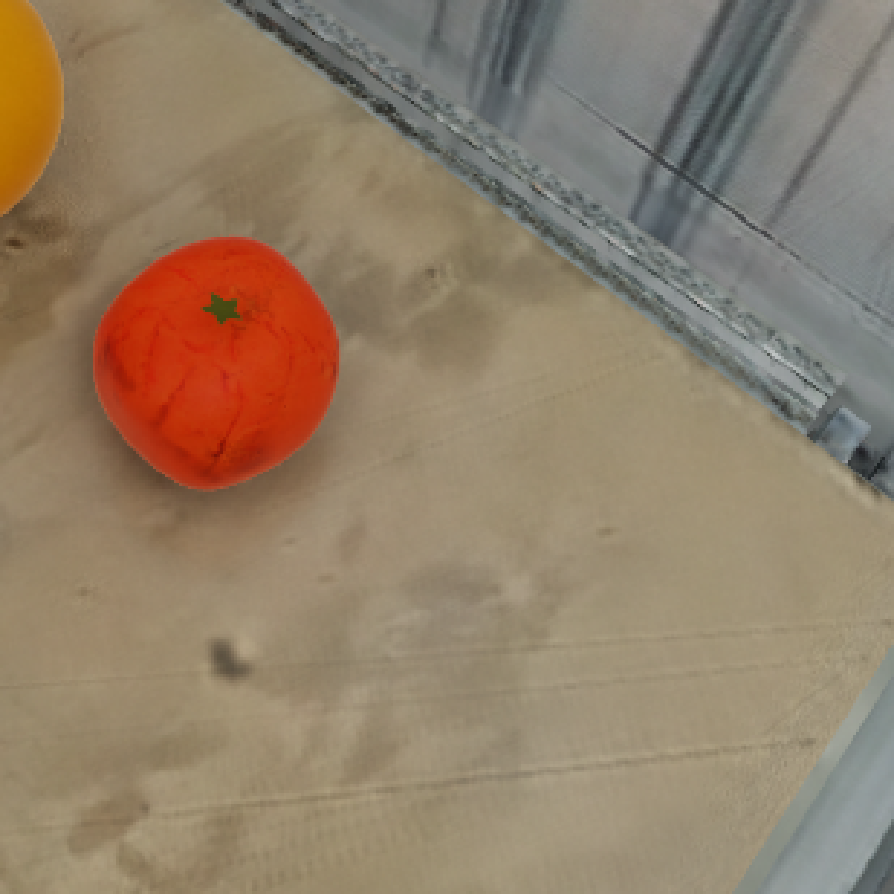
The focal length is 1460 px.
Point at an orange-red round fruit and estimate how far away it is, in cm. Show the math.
Pixel: (256, 342)
Endpoints: (133, 446), (303, 276)
Apparent size = √((303 − 133)² + (446 − 276)²) = 240 px
Actual size ≈ 5.9 cm
Depth = focal length × actual size / apparent size = 1460 × 5.9 / 240 = 35.9 cm
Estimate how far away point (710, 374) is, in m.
0.416
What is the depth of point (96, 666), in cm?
35.1
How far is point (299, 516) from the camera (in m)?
0.378
